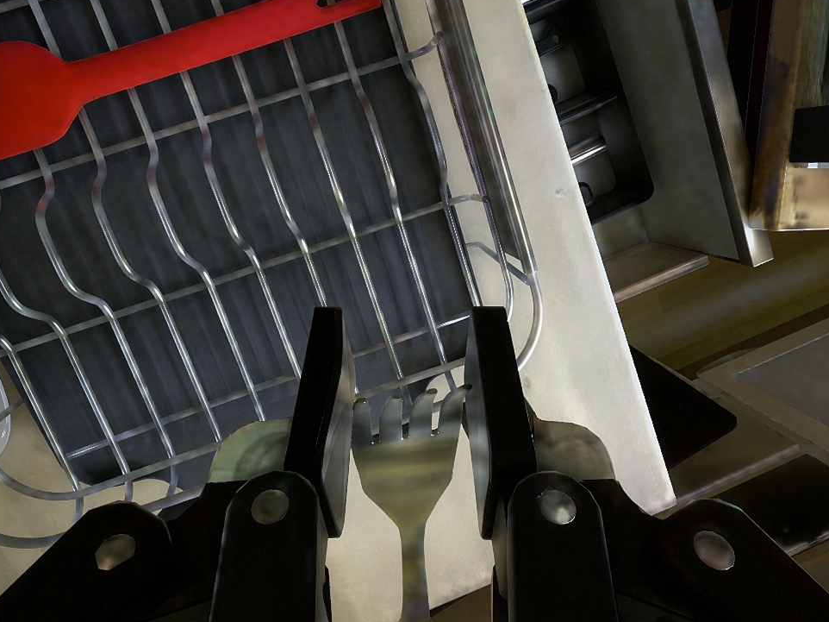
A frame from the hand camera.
From the look of it, the red spatula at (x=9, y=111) is 12 in from the camera.
Compared with the jaws, the red spatula is off to the left.
